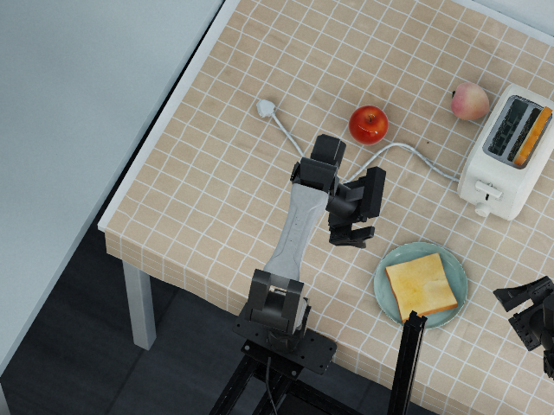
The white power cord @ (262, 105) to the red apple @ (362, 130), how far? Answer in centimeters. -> 21
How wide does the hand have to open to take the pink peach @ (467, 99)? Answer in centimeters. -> 8
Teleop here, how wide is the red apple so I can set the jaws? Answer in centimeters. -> 8
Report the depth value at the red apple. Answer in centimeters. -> 440
